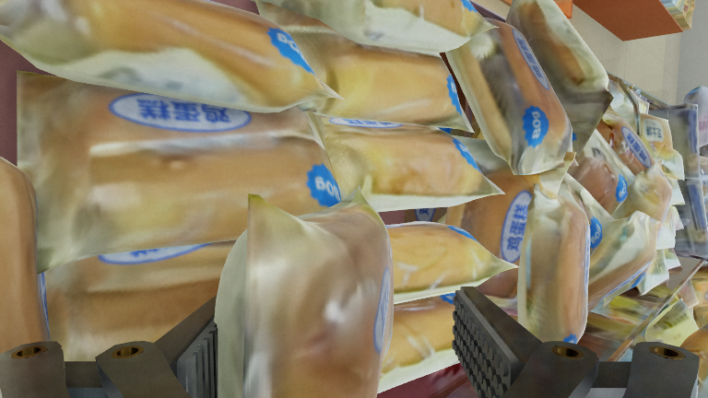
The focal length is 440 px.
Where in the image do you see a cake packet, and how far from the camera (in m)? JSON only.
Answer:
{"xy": [313, 306], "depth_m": 0.106}

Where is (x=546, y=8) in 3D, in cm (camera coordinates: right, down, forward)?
(16.1, -16.0, 36.8)

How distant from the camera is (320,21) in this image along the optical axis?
25.8 cm

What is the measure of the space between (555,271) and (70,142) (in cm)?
31.7

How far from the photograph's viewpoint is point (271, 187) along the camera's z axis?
200 millimetres

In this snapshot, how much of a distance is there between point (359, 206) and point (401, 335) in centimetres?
11.4

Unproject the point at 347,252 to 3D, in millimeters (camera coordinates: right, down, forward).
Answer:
(-2, 14, 117)

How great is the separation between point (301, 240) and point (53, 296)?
132 mm

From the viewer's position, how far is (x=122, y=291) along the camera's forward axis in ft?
0.57

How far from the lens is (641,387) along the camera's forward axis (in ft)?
0.25

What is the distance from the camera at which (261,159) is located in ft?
0.67

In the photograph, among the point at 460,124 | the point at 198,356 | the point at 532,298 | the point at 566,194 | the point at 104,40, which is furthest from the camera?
the point at 566,194

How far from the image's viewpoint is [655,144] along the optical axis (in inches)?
24.96

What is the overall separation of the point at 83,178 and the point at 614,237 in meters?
0.41

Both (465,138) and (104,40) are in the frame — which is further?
(465,138)

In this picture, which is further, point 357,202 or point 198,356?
point 357,202

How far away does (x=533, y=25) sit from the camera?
1.206 ft

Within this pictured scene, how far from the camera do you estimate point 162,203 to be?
6.86 inches
